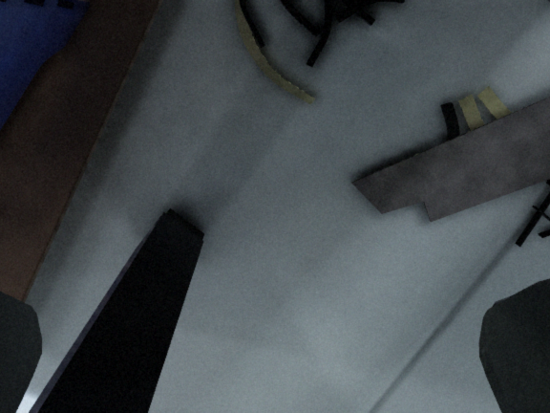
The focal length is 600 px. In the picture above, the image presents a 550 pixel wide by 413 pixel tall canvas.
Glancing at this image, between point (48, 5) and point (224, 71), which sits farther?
point (224, 71)

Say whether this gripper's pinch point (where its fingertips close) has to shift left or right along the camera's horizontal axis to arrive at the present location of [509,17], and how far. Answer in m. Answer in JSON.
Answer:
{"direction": "right", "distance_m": 0.192}

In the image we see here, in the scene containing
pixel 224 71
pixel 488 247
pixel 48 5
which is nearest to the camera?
pixel 48 5

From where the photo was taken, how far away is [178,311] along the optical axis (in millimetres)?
375

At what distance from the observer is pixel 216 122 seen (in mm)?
508

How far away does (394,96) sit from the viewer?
1.654 ft

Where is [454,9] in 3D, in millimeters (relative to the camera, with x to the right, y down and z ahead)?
(144, -158, 487)

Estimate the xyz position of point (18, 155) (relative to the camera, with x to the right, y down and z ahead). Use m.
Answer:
(-0.189, -0.038, 0.442)

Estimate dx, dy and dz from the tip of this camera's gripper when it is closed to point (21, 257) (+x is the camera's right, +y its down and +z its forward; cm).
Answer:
(-19.1, 2.2, 34.8)

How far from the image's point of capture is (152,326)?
338 mm

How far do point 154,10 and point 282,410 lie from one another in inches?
14.89

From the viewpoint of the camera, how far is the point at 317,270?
0.543 metres

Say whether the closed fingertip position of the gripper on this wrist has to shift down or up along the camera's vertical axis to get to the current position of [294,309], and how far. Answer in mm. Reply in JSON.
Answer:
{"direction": "down", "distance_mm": 77}

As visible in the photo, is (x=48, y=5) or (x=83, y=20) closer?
(x=48, y=5)

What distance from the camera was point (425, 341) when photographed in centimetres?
56.2

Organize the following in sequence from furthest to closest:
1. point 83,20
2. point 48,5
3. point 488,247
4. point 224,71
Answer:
point 488,247 > point 224,71 > point 83,20 > point 48,5

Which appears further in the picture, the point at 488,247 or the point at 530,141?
the point at 488,247

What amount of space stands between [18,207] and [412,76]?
1.079ft

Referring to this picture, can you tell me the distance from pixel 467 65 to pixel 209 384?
366 mm

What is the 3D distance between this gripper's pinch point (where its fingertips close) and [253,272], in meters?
0.431

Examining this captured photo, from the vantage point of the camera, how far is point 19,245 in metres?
0.460

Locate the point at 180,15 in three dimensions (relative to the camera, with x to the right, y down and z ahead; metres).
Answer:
(-0.076, -0.153, 0.486)

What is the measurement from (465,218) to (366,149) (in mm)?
108

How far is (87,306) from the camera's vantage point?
21.63 inches

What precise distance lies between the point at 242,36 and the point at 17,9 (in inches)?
7.84

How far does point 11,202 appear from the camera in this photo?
1.480ft

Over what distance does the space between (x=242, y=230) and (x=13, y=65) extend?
236mm
